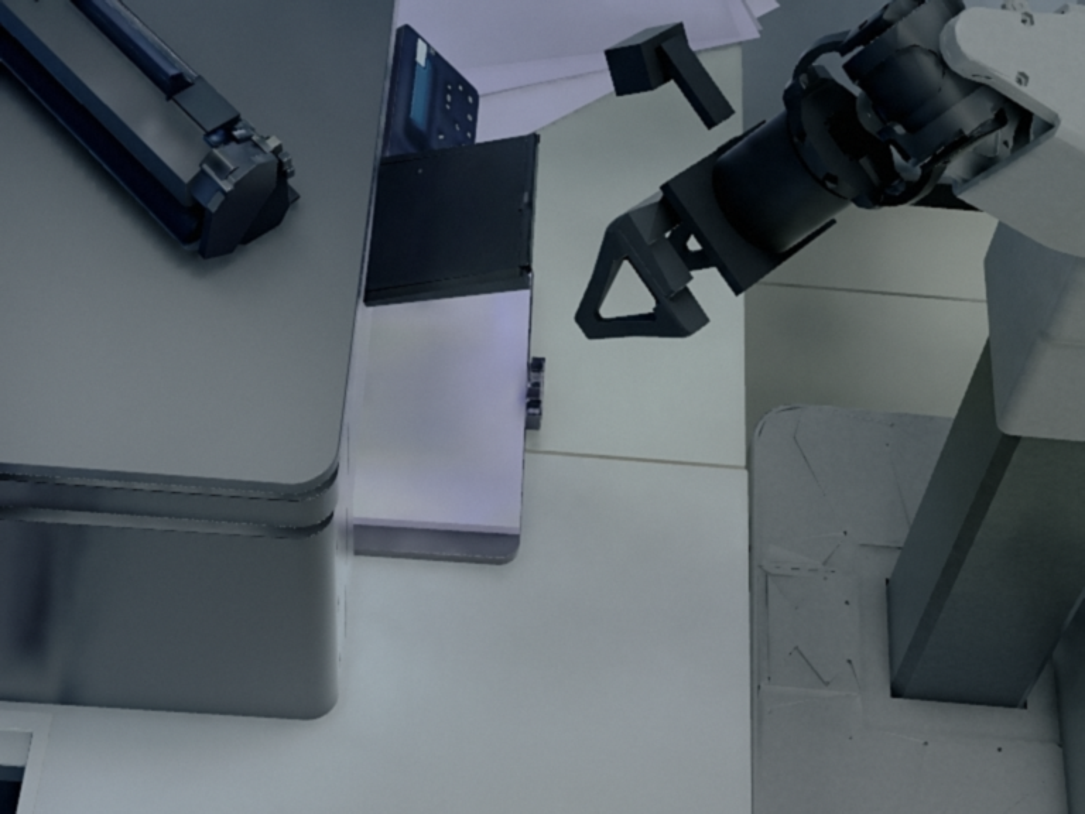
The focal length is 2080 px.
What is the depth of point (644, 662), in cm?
127.6
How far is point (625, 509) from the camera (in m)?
1.339
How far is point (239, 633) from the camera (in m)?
1.151
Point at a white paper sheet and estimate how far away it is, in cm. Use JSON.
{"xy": [547, 69], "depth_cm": 155.0}
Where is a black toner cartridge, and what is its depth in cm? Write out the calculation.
Pixel: (177, 161)
Opposite edges: (95, 156), (188, 65)
Size in the image = √((188 - 95)² + (156 - 65)²) = 130 px
True size ≈ 7.1 cm
Distance from the camera = focal length · true size / size in the image = 2080 · 7.1 / 130 = 113.6 cm
